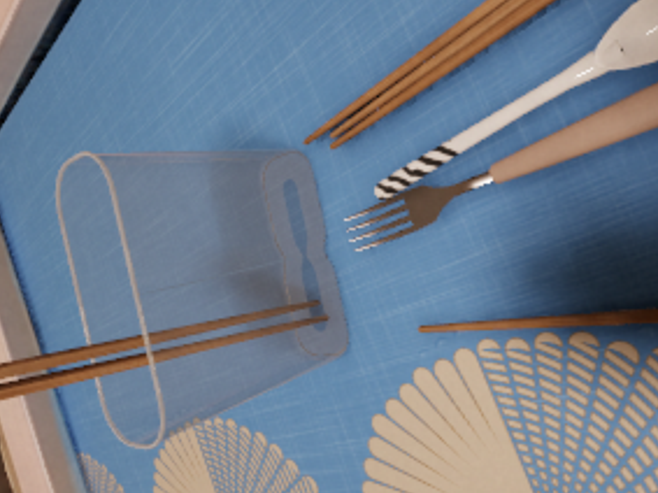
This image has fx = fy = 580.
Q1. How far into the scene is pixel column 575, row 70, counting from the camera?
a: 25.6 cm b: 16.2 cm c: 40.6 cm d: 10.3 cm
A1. a: 25.6 cm

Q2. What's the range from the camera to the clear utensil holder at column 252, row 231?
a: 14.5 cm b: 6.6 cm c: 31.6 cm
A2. c: 31.6 cm

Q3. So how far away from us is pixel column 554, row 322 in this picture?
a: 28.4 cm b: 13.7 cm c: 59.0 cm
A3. a: 28.4 cm

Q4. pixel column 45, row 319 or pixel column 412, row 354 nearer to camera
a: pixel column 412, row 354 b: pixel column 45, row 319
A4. a: pixel column 412, row 354

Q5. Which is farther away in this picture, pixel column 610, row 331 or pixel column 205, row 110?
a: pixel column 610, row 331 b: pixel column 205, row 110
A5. b: pixel column 205, row 110

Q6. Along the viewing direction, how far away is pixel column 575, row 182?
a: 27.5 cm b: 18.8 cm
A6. a: 27.5 cm

